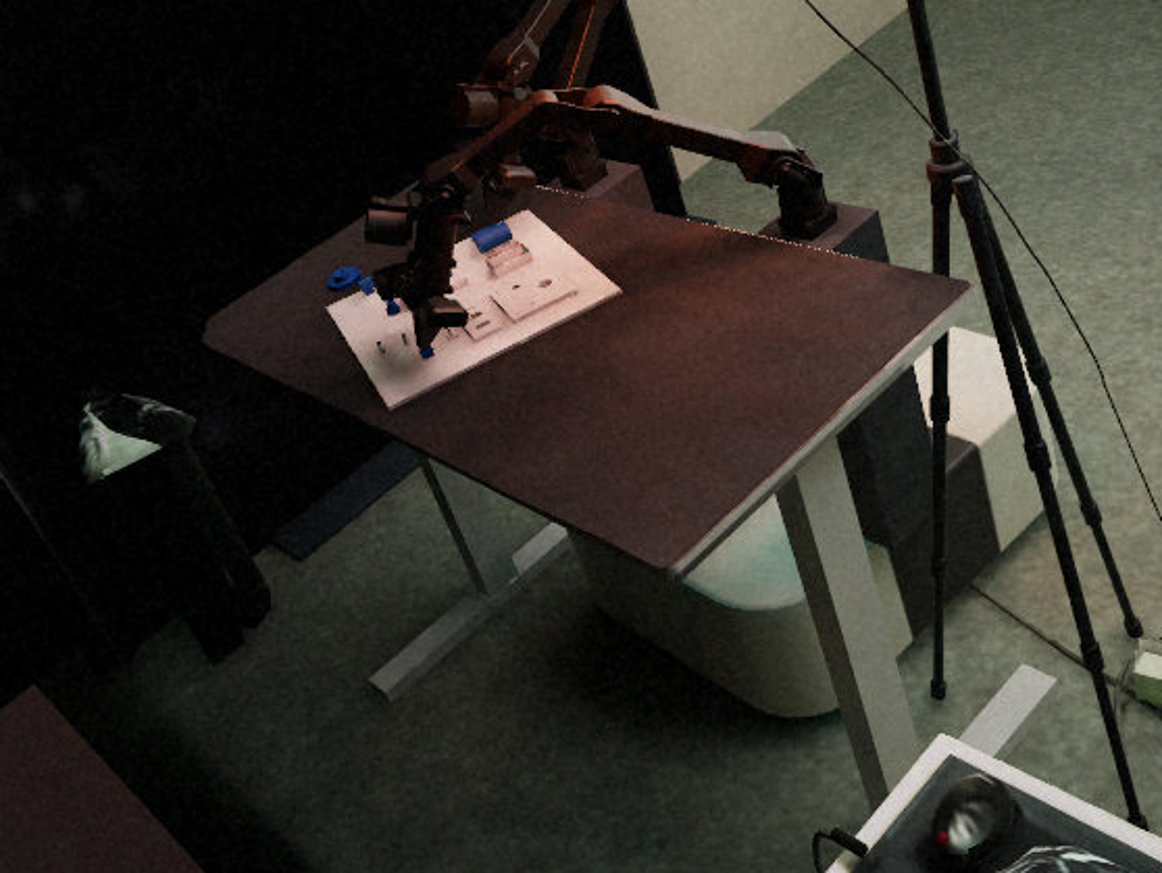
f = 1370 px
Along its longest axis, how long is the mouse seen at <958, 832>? 0.3 feet.
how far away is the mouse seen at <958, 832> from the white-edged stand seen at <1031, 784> 0.4 feet.
